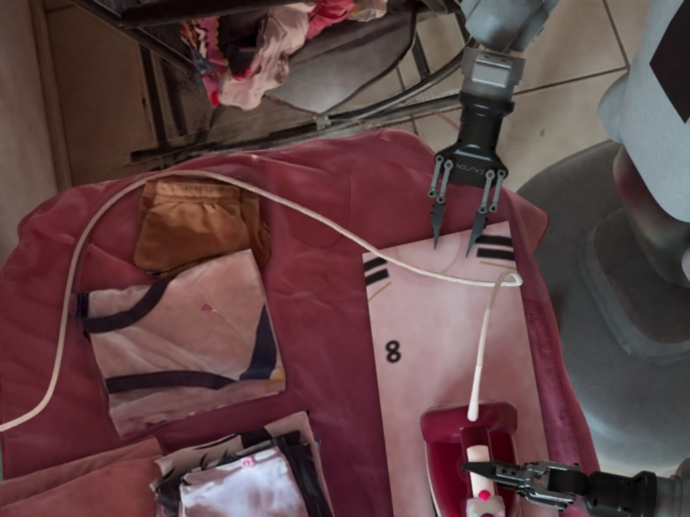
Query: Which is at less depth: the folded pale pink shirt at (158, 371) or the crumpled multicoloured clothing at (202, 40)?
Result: the folded pale pink shirt
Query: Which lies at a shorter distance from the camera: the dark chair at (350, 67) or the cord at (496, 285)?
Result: the cord
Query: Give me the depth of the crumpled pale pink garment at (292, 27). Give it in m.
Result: about 1.71 metres
